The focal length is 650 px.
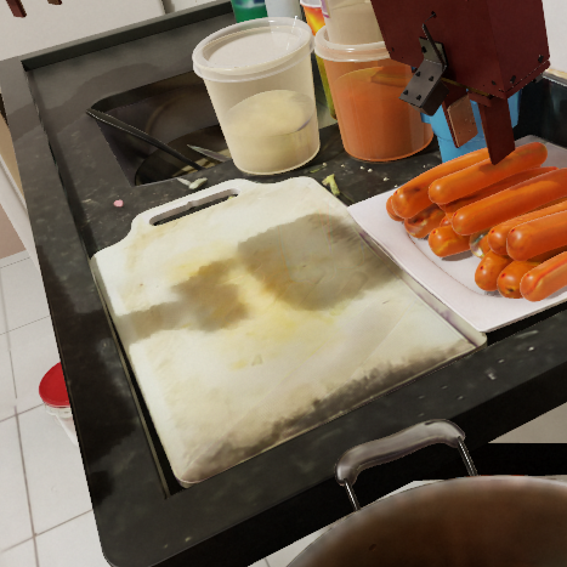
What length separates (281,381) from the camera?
0.477 m

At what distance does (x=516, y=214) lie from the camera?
21.07 inches

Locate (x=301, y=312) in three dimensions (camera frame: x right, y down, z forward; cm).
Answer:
(1.5, 2.5, 53.8)

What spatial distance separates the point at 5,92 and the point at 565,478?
3.511ft

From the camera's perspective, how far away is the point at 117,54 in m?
1.291

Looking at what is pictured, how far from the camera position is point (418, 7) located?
1.558 feet

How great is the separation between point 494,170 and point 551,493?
12.72 inches

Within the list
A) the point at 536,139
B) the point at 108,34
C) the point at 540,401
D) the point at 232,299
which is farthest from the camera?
the point at 108,34

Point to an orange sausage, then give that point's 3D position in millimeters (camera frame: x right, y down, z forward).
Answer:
[457,181], at (145, -85, 541)

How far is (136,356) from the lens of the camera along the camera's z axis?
53.7 centimetres

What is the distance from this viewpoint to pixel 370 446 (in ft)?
1.156

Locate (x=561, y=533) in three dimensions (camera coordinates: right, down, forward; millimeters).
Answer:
(144, 130, 316)

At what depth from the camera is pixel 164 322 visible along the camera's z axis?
1.858ft

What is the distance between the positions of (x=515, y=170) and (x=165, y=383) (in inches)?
13.63

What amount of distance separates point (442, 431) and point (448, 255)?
237 mm

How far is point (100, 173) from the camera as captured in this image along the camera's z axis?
86.6cm

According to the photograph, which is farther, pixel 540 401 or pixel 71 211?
pixel 71 211

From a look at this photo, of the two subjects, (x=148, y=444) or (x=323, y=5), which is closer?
(x=148, y=444)
